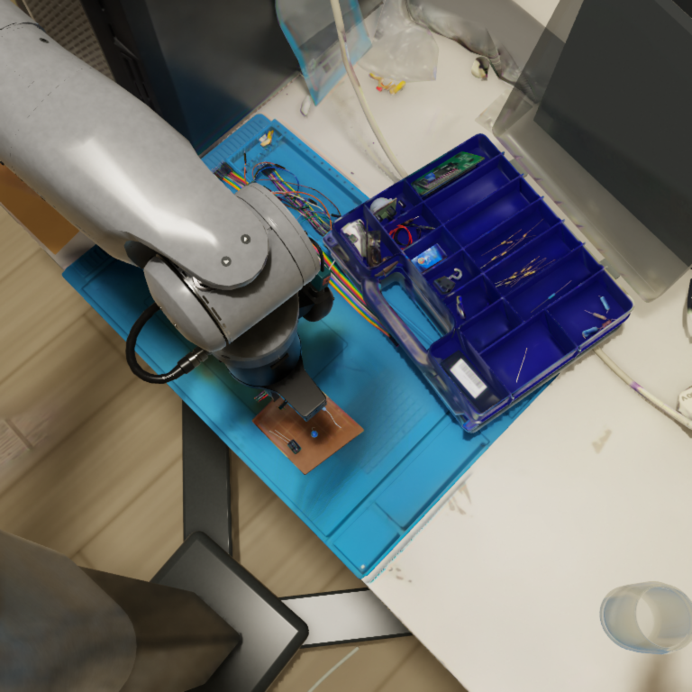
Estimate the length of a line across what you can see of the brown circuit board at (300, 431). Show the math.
True size ≈ 7.2 cm
Edge pixels: (281, 451), (332, 401)
Apparent size = √((332 - 281)² + (451 - 401)²) = 71 px
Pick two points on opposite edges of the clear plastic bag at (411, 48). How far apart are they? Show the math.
True size ≈ 8.5 cm
Edge pixels: (375, 31), (437, 60)
Apparent size = √((437 - 375)² + (60 - 31)²) = 68 px
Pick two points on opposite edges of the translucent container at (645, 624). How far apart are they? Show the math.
True size ≈ 5.7 cm
Edge pixels: (645, 582), (645, 653)
Apparent size = 653 - 582 = 71 px
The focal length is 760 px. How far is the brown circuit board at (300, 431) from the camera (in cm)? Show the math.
Depth = focal length × true size / apparent size = 760 × 7.2 / 71 = 77.1 cm
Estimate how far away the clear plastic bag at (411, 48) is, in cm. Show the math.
Depth = focal length × true size / apparent size = 760 × 8.5 / 68 = 95.0 cm
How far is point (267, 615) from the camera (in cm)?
132.0
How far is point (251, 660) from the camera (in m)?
1.295
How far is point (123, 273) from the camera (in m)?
0.824
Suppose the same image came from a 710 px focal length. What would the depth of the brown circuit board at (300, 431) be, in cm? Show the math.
Depth = focal length × true size / apparent size = 710 × 7.2 / 71 = 72.0 cm
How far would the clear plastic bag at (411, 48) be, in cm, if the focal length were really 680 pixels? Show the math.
Depth = focal length × true size / apparent size = 680 × 8.5 / 68 = 85.0 cm
